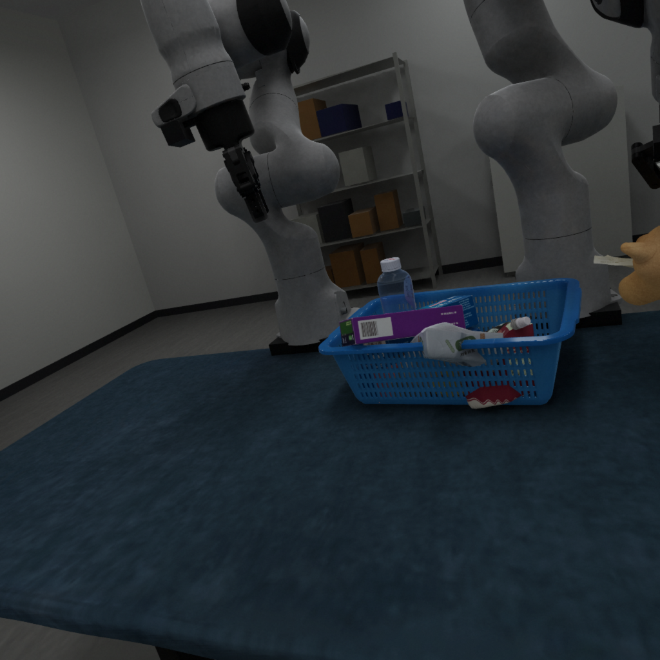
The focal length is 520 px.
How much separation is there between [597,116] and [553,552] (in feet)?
2.271

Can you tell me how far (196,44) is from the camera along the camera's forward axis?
666mm

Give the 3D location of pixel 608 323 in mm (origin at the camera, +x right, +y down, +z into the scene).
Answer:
(465, -10, 863)

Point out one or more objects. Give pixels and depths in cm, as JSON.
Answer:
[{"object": "blue basket", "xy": [561, 291], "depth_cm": 80.2}, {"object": "red pouch", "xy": [493, 398], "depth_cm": 67.3}, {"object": "purple toothpaste box", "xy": [412, 322], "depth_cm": 73.5}, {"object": "plush dinosaur", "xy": [645, 247], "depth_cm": 60.8}]

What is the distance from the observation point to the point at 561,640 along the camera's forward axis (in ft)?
1.189

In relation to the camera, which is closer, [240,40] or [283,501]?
[283,501]

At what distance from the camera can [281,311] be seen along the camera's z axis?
3.616 ft

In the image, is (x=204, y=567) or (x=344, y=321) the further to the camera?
(x=344, y=321)

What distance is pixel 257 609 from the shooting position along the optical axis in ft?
1.482

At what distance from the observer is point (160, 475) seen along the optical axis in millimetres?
722

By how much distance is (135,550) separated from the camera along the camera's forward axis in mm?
571

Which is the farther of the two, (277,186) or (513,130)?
(277,186)

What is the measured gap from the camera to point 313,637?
41.1 cm

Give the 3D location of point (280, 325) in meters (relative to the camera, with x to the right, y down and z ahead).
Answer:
(-0.108, -0.009, 1.125)

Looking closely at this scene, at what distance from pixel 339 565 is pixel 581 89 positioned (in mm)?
771

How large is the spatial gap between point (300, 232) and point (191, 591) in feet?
2.299

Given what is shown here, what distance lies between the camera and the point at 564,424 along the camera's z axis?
616 mm

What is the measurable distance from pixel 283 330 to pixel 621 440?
2.293ft
